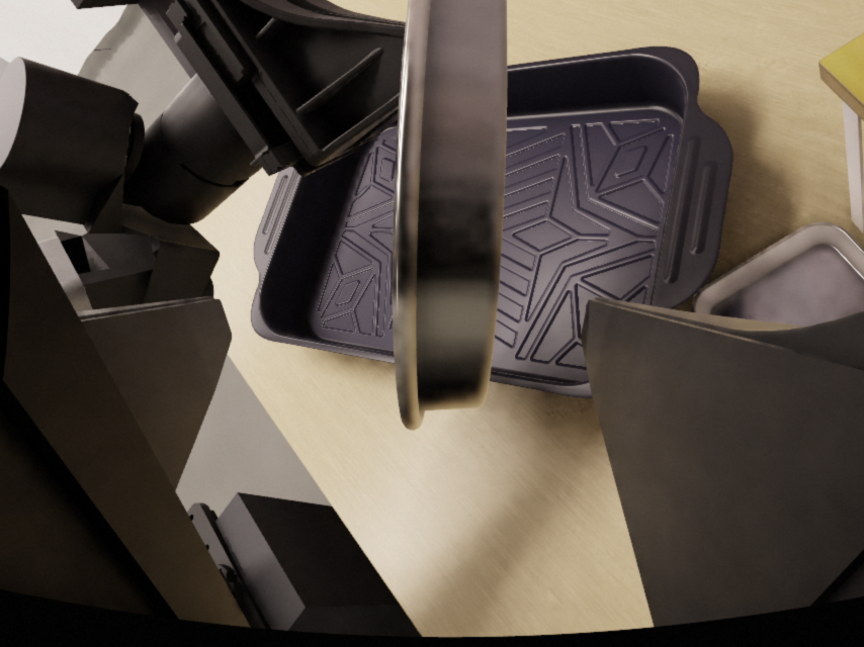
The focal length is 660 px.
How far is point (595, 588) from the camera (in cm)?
43.8
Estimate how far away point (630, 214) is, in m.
0.531
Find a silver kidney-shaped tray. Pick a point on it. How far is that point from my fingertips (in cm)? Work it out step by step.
Where the fingertips would meet: at (404, 315), depth: about 13.4 cm
Silver kidney-shaped tray: at (442, 26), depth: about 13.2 cm
Forward = object depth - fingertip depth = 13.2 - 13.4 = -0.2 cm
Right of the fingertips: about 0.8 cm
Down from the fingertips: about -5.8 cm
Straight-line distance = sqrt(forward^2 + right^2 + down^2) = sqrt((-0.2)^2 + 0.8^2 + (-5.8)^2) = 5.9 cm
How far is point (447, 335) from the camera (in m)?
0.134
